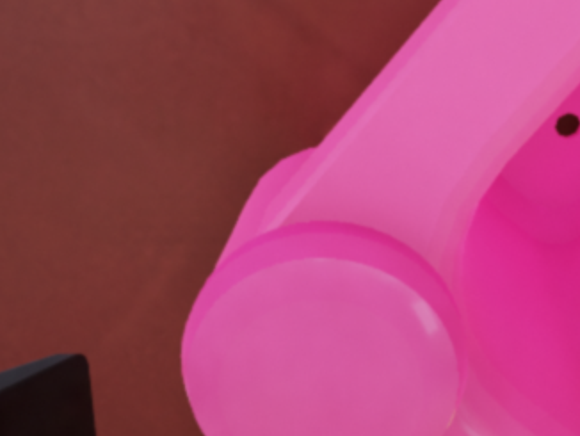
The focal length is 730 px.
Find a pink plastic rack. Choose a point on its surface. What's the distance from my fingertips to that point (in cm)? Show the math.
Where the fingertips would meet: pixel (349, 412), depth ≈ 7.3 cm
Pink plastic rack: pixel (342, 369), depth ≈ 7.0 cm
Ahead = object depth - fingertip depth = 7.0 - 7.3 = -0.3 cm
Right of the fingertips ≈ -0.1 cm
Down from the fingertips ≈ -0.5 cm
Straight-line distance = √(ahead² + right² + down²) = √((-0.3)² + (-0.1)² + (-0.5)²) = 0.6 cm
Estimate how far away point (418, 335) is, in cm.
7.0
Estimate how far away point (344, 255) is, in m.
0.070
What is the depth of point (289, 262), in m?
0.070
